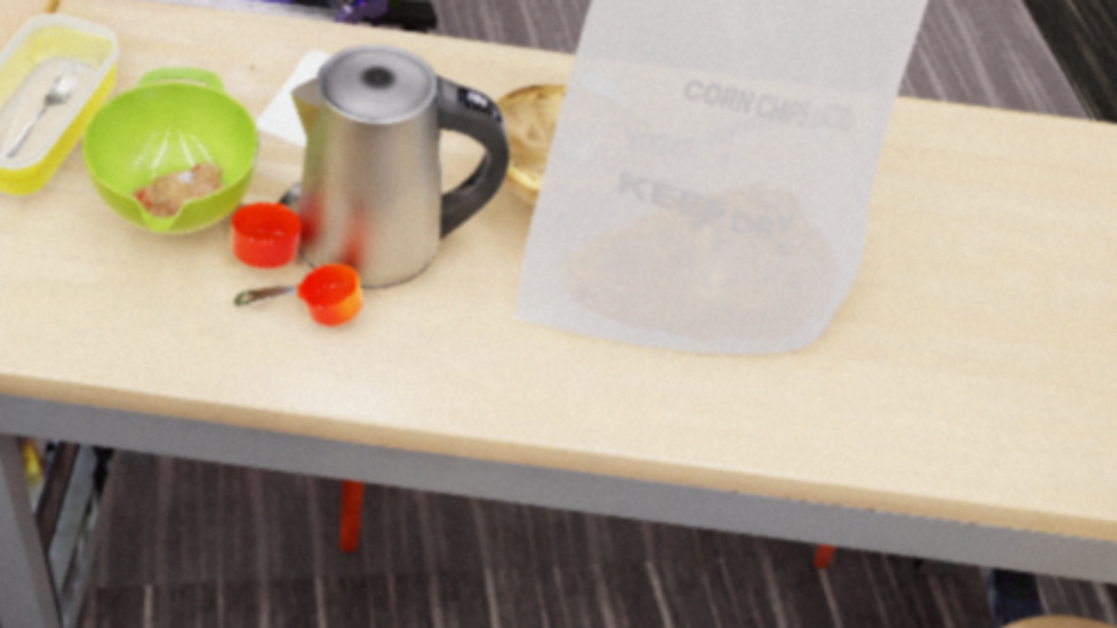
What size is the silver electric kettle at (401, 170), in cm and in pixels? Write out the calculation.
Real size ≈ 24.5 cm
Endpoints: (396, 47), (406, 281)
Apparent size = √((406 - 396)² + (281 - 47)²) = 234 px
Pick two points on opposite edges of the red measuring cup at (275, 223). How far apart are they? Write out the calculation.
Real size ≈ 7.1 cm
Endpoints: (232, 222), (299, 224)
Apparent size = √((299 - 232)² + (224 - 222)²) = 67 px
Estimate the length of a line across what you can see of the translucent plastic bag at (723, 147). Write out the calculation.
Real size ≈ 33.1 cm
Endpoints: (561, 105), (871, 186)
Apparent size = √((871 - 561)² + (186 - 105)²) = 320 px
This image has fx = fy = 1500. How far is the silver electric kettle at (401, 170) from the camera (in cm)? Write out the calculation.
Depth = focal length · real size / apparent size = 1500 · 24.5 / 234 = 157.1 cm
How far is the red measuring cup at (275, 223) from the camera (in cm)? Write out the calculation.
Depth = focal length · real size / apparent size = 1500 · 7.1 / 67 = 159.0 cm
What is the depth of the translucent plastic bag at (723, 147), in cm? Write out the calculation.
Depth = focal length · real size / apparent size = 1500 · 33.1 / 320 = 155.2 cm
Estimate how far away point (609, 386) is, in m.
1.518
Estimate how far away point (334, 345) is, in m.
1.529
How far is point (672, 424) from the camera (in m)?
1.493
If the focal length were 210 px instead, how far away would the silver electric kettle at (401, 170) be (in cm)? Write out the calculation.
Depth = focal length · real size / apparent size = 210 · 24.5 / 234 = 22.0 cm
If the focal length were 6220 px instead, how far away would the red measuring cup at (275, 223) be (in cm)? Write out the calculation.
Depth = focal length · real size / apparent size = 6220 · 7.1 / 67 = 659.1 cm
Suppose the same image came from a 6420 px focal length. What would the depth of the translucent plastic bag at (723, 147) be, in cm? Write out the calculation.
Depth = focal length · real size / apparent size = 6420 · 33.1 / 320 = 664.1 cm
